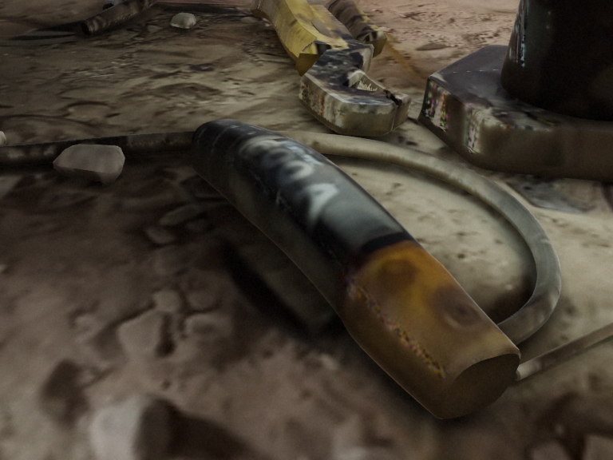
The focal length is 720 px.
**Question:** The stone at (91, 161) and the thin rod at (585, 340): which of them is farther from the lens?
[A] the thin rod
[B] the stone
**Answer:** [B] the stone

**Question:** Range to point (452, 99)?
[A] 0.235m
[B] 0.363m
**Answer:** [B] 0.363m

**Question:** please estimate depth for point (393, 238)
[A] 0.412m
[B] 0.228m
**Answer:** [B] 0.228m

